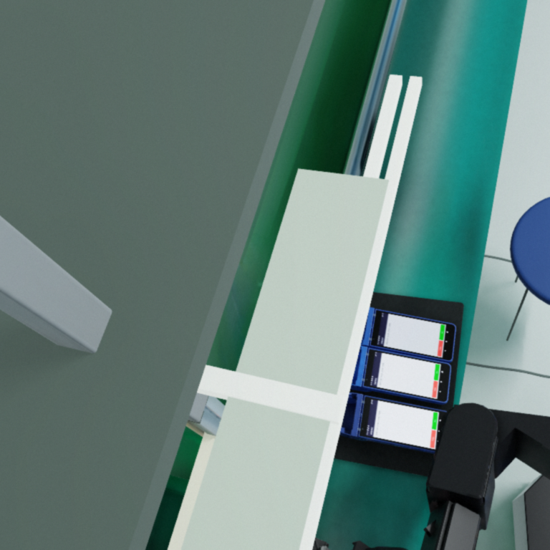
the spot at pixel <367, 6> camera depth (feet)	5.5
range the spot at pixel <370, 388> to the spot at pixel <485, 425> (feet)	0.8
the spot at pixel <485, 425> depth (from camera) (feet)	3.2
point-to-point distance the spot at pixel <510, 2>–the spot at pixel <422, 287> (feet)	2.7
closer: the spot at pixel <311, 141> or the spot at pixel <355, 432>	spot at pixel <355, 432>
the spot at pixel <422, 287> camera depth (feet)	4.3
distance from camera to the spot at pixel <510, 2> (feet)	5.2
